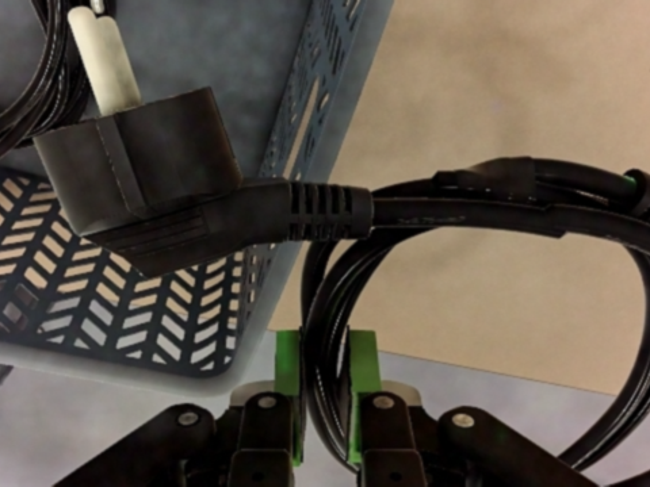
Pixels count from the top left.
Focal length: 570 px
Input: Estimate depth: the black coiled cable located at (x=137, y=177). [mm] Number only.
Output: 105
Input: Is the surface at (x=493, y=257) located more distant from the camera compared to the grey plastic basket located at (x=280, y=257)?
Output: Yes
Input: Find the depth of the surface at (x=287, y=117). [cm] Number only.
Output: 27.5
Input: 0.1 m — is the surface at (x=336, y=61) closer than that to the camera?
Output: No
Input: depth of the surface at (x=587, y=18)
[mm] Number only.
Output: 291
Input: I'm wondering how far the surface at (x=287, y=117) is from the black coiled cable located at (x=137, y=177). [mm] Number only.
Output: 178
